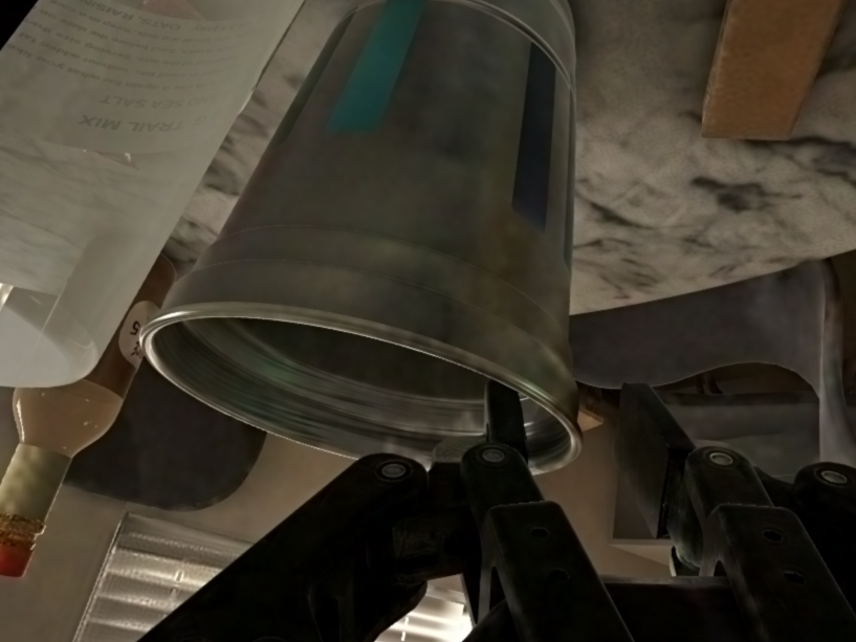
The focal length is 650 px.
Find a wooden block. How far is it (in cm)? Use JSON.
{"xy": [751, 52], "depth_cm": 16.7}
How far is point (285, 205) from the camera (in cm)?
12.0
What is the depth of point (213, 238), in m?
0.341
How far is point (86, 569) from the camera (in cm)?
127.0
